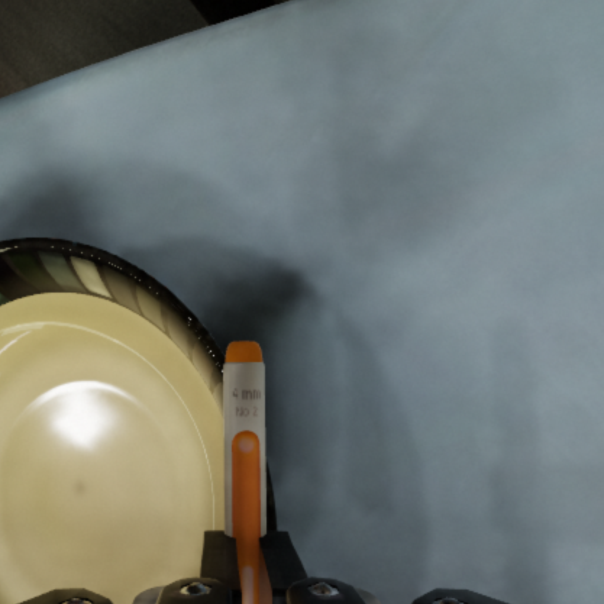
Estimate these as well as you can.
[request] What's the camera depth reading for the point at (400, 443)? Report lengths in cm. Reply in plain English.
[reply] The point at (400, 443) is at a depth of 21.1 centimeters.
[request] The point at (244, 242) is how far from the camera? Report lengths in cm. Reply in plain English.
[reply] Looking through the camera, the point at (244, 242) is about 23.6 centimeters away.
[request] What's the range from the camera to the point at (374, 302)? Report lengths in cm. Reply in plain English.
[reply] Measured from the camera, the point at (374, 302) is 21.7 centimeters away.
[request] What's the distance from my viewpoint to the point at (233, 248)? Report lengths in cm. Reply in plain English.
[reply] Along the camera's viewing axis, the point at (233, 248) is 23.7 centimeters out.
